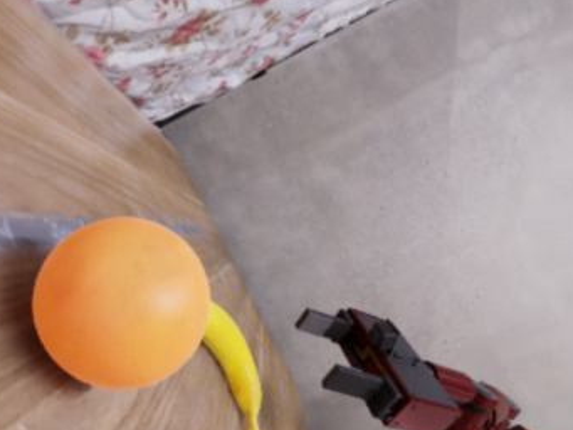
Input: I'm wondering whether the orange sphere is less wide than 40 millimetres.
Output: No.
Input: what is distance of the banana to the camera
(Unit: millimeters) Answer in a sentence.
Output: The estimated depth of the banana from the camera is 388 millimetres.
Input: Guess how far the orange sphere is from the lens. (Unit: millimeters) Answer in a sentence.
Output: The camera is separated from the orange sphere by 139 millimetres.
